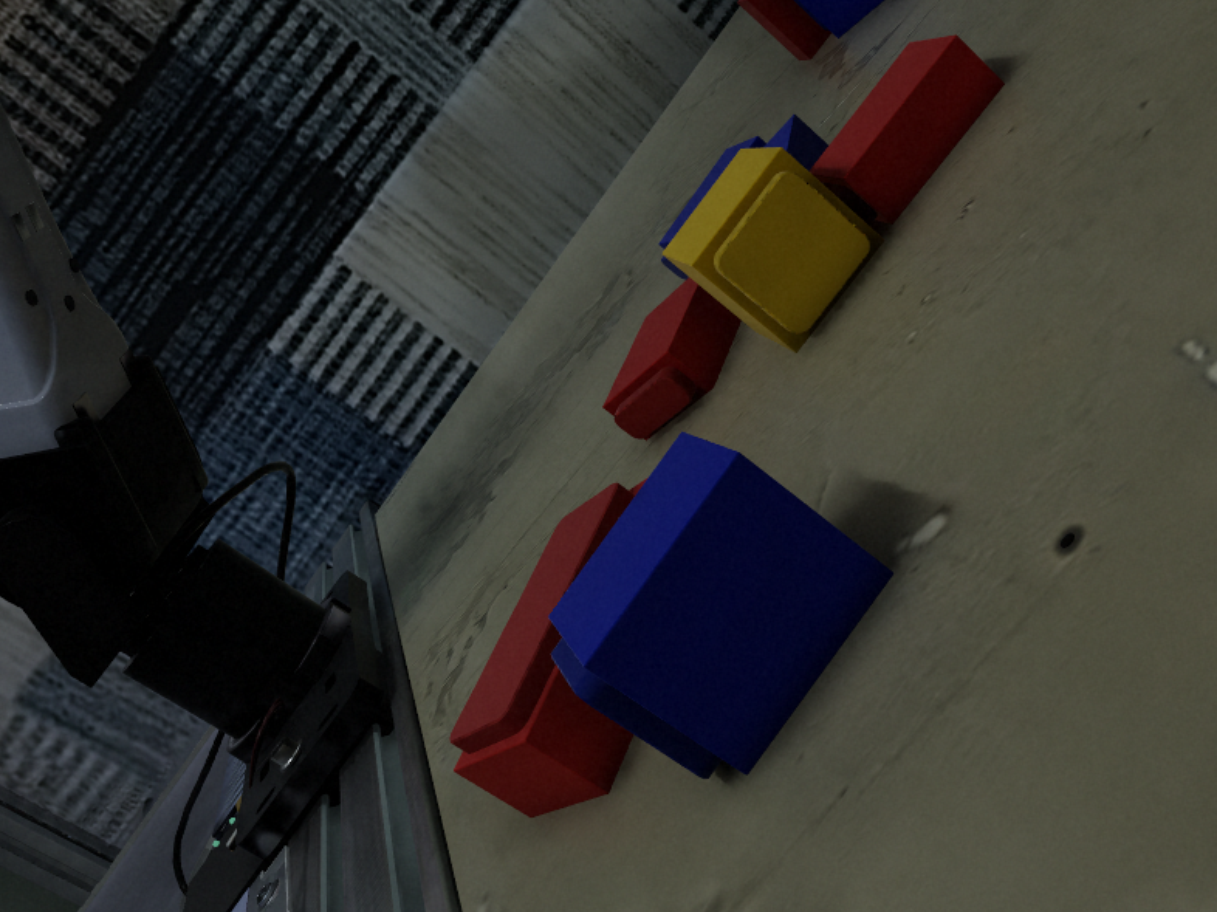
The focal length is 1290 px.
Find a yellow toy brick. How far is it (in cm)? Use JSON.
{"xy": [761, 237], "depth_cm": 28.1}
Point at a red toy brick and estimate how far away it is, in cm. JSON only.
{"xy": [663, 372], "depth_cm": 33.1}
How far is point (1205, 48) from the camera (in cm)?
21.6
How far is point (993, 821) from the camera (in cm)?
14.5
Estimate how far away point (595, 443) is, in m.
0.403
